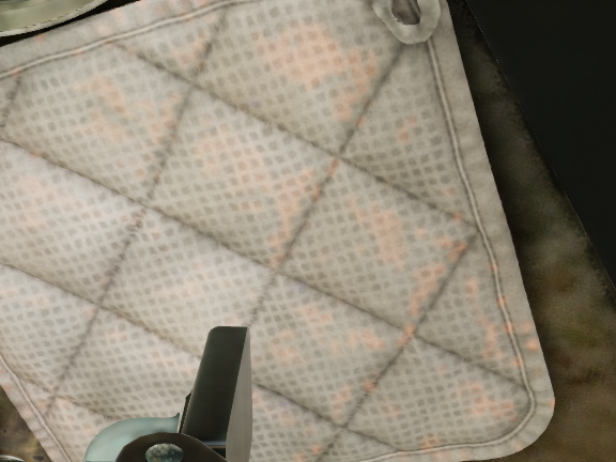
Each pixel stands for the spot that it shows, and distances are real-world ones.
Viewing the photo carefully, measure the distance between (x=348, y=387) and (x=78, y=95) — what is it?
0.140m

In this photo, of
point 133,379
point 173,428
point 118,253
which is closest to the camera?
point 173,428

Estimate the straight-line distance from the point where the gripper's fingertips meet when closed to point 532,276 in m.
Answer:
0.153

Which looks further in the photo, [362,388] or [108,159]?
[362,388]

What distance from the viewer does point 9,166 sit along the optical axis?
31.5cm

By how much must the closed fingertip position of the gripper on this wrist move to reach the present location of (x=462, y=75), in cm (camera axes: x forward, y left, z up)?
(10.6, -1.2, 6.8)

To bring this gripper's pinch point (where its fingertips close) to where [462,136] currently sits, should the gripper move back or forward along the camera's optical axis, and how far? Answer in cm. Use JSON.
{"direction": "forward", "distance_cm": 11.5}

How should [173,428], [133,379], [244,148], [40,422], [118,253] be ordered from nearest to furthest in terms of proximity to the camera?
[173,428], [244,148], [118,253], [133,379], [40,422]

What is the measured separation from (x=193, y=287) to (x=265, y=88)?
0.264 ft

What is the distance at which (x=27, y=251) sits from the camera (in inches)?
13.05

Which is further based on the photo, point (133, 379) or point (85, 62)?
point (133, 379)

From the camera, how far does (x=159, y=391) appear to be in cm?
35.6

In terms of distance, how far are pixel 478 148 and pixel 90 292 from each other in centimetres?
14.7

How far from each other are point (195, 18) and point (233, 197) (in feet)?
0.195

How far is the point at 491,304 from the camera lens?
0.315 m

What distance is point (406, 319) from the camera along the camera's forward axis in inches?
12.71

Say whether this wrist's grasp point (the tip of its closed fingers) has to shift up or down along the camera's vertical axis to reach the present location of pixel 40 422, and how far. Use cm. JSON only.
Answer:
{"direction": "down", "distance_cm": 5.5}

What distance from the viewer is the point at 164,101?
29.4 centimetres

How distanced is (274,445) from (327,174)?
0.389ft

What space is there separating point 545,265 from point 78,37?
6.62 inches

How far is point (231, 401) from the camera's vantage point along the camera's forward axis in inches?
5.12

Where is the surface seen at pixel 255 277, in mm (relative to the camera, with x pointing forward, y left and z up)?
(323, 18, -16)

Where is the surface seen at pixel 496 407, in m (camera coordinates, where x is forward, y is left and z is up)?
(0.336, -0.068, -0.064)

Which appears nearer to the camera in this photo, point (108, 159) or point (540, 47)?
point (540, 47)

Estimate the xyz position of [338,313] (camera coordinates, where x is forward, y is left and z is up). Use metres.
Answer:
(0.327, -0.011, -0.029)

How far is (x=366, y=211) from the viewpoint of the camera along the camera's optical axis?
0.303 meters

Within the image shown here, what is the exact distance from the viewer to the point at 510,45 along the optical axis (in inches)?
10.77
